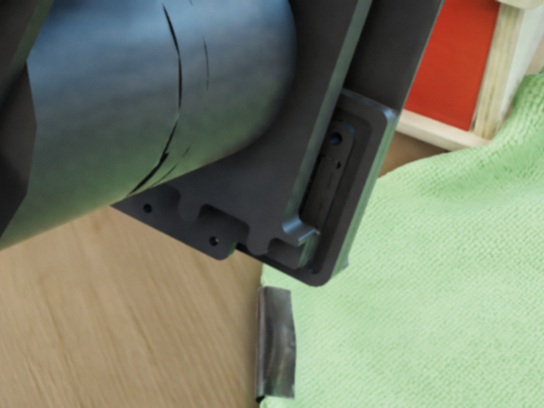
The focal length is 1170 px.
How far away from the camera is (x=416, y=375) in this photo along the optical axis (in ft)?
1.527

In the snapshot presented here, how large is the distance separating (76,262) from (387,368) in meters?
0.139

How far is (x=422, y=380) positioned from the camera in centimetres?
46.4

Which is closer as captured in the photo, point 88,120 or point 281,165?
point 88,120

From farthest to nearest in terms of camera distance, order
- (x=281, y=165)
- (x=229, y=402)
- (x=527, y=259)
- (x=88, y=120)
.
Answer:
(x=527, y=259) > (x=229, y=402) > (x=281, y=165) > (x=88, y=120)

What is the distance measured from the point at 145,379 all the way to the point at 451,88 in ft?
0.591

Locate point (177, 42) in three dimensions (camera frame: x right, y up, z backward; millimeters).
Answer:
(-18, 30, -220)

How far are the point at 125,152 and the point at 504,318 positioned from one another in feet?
0.993

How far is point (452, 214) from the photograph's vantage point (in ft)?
1.658

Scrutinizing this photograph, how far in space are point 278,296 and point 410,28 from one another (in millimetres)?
216

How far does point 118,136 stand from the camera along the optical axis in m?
0.204

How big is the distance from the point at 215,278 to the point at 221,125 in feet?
0.836

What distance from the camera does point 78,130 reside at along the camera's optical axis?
19.1cm

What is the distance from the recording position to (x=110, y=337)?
1.572 ft

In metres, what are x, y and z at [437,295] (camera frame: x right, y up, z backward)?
(0.069, -0.038, -0.488)

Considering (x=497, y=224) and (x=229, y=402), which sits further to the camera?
(x=497, y=224)

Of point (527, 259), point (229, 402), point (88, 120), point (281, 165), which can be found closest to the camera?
point (88, 120)

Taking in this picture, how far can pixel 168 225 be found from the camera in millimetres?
302

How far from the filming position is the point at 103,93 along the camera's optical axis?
19.7 centimetres

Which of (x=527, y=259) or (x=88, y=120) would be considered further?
(x=527, y=259)

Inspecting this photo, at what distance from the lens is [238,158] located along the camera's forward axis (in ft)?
0.929

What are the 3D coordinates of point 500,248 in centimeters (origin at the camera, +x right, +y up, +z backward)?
(9.7, -1.9, -49.8)

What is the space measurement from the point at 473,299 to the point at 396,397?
56 mm
